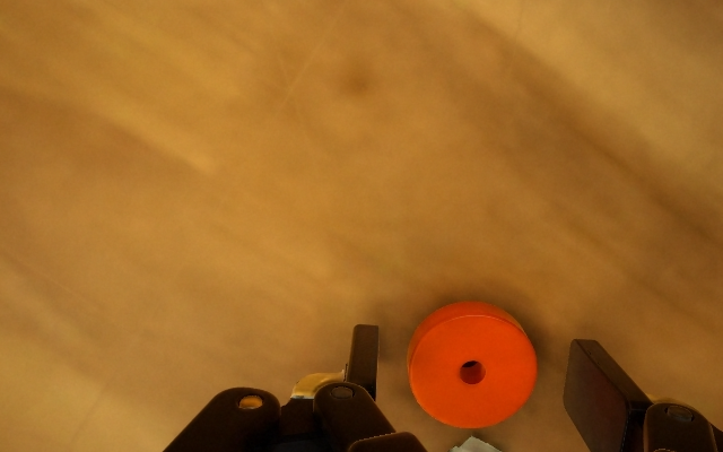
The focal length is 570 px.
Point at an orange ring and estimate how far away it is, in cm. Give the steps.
Location: (495, 338)
Endpoints: (408, 364), (537, 364)
Apparent size = 537 - 408 = 129 px
Physical size ≈ 3.7 cm
Distance from the camera = focal length × physical size / apparent size = 570 × 3.7 / 129 = 16.3 cm
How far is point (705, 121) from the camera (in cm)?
15.4
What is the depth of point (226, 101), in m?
0.154
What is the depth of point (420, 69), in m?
0.152
